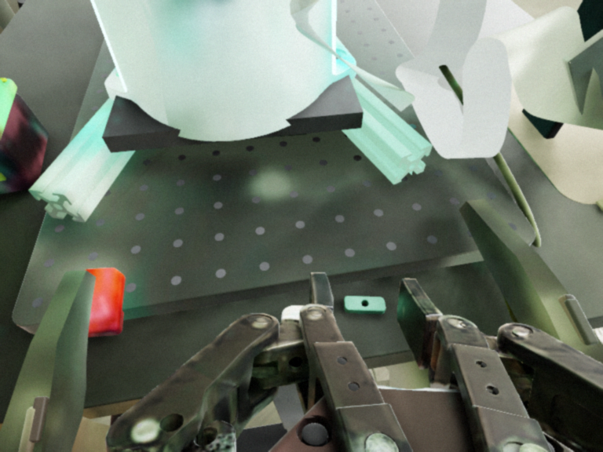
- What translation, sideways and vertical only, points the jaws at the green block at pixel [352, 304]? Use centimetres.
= left by 0.1; down by 1.9
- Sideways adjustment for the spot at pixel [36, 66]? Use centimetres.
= left by 31.7
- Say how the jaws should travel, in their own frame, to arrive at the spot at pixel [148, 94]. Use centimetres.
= left by 12.8; up by 9.8; forward by 8.5
